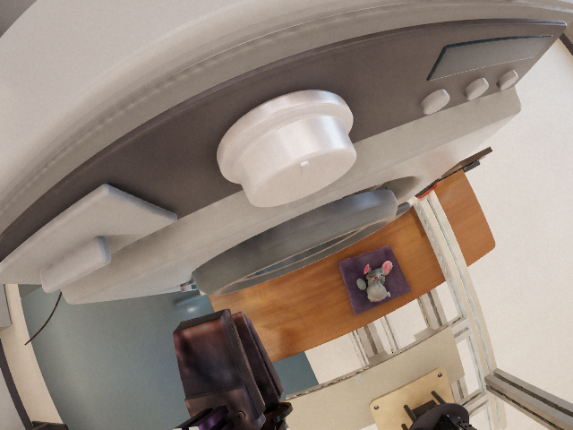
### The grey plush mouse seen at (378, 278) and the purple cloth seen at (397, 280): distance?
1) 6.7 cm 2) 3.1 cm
1

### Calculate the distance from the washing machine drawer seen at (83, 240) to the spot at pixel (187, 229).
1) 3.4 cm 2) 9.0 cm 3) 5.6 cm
3

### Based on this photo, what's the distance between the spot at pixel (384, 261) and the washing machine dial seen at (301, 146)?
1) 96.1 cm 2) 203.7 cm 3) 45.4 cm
3

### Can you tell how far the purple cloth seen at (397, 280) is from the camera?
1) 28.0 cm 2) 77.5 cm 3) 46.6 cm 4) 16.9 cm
3

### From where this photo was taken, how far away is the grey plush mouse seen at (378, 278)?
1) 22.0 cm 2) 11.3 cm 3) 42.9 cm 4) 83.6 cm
3

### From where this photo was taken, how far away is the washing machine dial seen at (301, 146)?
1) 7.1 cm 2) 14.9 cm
1

